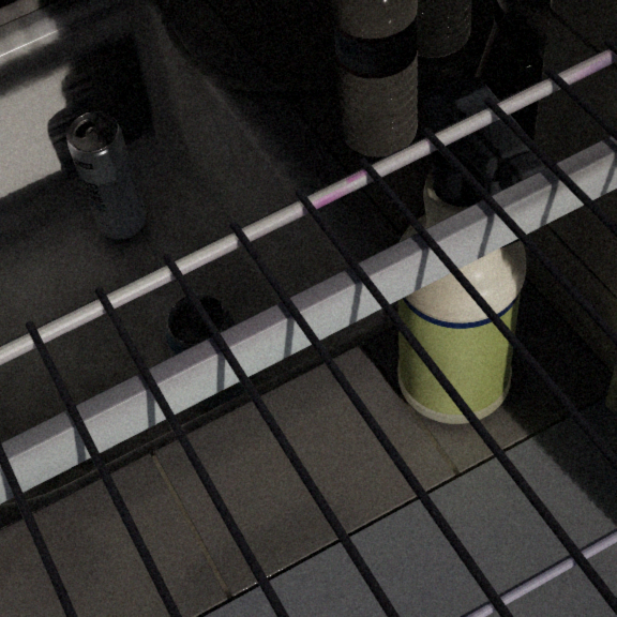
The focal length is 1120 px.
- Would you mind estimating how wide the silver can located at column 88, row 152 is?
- Roughly 5.6 cm
